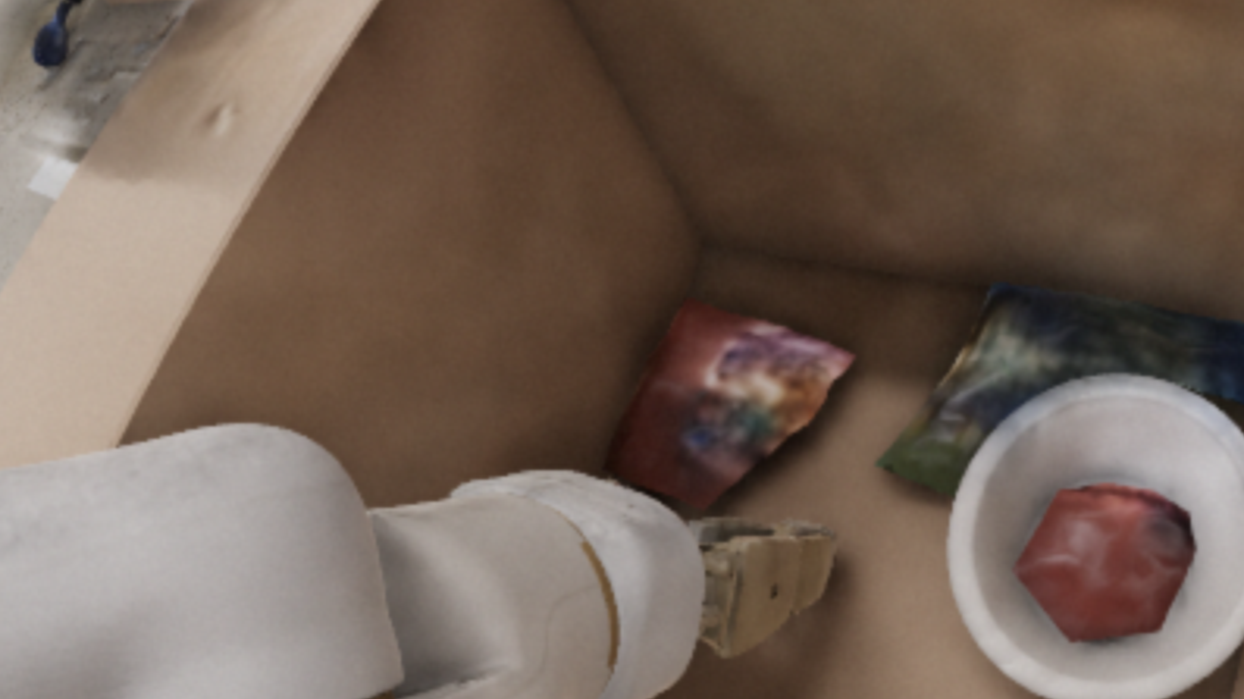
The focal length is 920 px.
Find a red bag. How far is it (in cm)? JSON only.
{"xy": [690, 421], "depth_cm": 43.3}
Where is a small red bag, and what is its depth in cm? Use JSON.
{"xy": [1082, 581], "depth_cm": 31.9}
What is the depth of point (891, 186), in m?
0.397
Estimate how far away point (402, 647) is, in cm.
21.0
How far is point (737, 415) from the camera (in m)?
0.427
